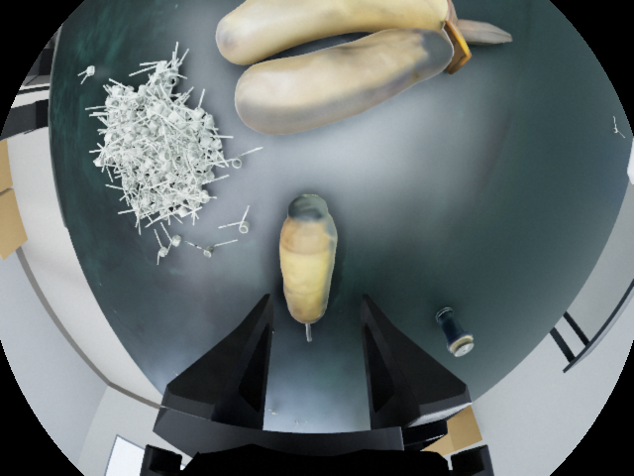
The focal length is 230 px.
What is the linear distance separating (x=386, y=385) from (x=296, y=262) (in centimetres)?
7.6

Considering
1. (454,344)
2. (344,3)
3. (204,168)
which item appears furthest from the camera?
(454,344)

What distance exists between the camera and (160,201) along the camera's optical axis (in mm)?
96

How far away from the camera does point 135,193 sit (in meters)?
0.094

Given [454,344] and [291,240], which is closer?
[291,240]

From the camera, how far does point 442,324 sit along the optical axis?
135mm

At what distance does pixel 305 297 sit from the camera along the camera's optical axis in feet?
0.339

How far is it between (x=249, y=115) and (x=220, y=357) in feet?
0.264

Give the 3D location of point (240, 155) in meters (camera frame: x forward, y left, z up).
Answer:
(0.090, 0.033, 0.035)

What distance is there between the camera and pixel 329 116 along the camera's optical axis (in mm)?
65

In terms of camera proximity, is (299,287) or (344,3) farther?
(299,287)

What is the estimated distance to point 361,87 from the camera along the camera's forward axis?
2.24 inches

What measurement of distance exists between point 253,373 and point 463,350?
125mm

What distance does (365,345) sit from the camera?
0.359ft

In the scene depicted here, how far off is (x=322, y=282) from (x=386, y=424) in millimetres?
69

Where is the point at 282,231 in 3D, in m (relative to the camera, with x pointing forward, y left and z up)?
(0.094, 0.014, 0.003)

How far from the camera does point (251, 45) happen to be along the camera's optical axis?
52mm

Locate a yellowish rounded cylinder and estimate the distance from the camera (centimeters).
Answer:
(303, 292), 10.1 centimeters
